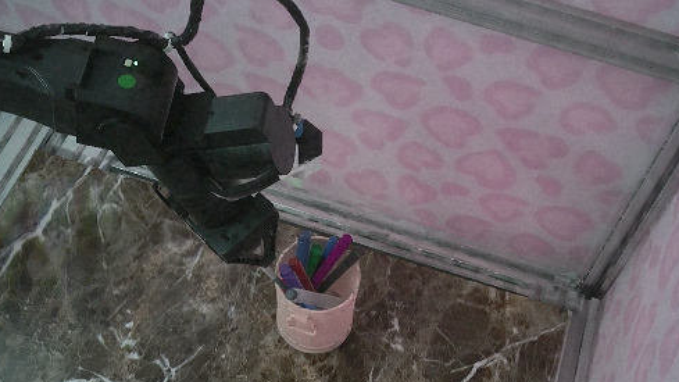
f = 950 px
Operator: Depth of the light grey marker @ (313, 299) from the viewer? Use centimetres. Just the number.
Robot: 103.3
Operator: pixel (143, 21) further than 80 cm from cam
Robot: Yes.
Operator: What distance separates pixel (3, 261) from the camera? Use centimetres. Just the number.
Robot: 113.7
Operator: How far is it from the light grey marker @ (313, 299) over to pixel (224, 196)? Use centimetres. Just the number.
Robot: 27.8
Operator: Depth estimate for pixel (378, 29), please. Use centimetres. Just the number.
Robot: 99.2
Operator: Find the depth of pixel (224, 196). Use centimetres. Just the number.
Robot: 78.8
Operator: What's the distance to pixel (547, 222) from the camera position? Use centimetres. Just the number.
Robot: 115.9
